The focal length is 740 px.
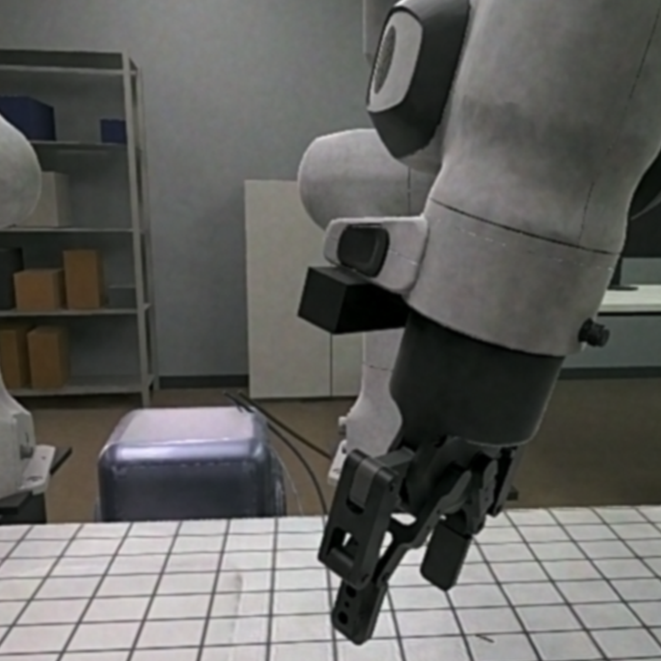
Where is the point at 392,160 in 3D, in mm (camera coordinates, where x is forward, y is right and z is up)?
(752, 62, 167)

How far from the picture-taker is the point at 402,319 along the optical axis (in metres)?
0.388

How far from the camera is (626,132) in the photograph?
281 millimetres

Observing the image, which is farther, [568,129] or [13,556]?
[13,556]

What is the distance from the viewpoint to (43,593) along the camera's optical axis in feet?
1.957

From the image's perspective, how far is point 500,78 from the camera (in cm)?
28.9

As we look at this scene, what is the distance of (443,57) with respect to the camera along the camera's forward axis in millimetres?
328

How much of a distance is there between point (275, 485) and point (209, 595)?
413mm

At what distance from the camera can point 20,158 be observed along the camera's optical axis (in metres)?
0.723

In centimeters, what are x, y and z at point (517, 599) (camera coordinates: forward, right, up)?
(57.7, 15.1, -21.7)

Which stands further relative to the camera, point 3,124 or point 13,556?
point 3,124

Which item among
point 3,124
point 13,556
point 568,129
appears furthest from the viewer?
point 3,124

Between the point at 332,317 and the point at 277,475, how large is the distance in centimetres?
70.7

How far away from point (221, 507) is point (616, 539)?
46.0cm

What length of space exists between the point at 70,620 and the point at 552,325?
44.2 centimetres

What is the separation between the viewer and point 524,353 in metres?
0.311

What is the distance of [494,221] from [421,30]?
10.2cm

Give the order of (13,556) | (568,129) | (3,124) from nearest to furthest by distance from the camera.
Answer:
(568,129) < (13,556) < (3,124)

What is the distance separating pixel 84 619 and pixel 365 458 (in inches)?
13.93

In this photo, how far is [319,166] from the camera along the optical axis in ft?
2.548

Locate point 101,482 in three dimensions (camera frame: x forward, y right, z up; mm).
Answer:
(892, -273, -184)

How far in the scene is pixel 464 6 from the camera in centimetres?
32.5
